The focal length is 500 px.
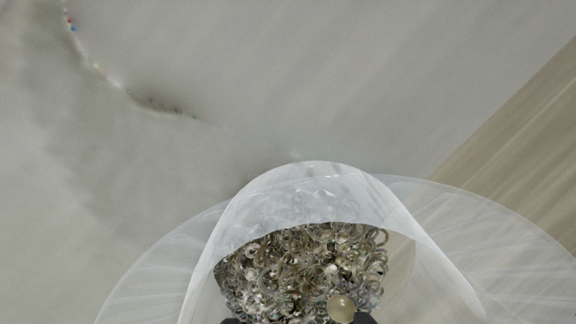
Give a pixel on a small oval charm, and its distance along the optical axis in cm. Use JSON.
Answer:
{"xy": [343, 304], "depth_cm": 12.2}

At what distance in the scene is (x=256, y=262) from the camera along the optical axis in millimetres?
123

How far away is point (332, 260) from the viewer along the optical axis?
0.12 meters

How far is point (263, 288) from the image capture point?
0.415 ft

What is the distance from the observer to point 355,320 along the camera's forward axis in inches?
4.01

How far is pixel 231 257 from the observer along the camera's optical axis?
12.7cm

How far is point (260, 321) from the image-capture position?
0.13 m

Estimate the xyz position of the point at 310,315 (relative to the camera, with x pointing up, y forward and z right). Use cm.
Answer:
(-4.0, 12.9, 0.6)

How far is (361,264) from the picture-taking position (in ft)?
0.41

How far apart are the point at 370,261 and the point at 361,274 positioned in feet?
0.04

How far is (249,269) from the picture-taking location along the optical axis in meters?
0.13

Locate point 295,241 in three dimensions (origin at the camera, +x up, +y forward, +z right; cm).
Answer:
(-2.0, 12.4, 0.2)

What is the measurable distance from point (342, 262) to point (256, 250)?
0.070 feet
